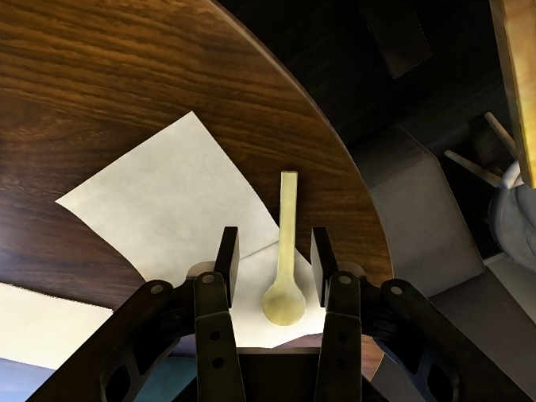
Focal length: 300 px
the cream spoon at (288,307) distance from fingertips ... 12.4 cm
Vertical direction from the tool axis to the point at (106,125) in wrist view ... Up
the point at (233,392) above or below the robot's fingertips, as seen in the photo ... Below
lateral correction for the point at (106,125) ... Left
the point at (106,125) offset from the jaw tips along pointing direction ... 4.3 cm
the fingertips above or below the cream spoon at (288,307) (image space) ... Above
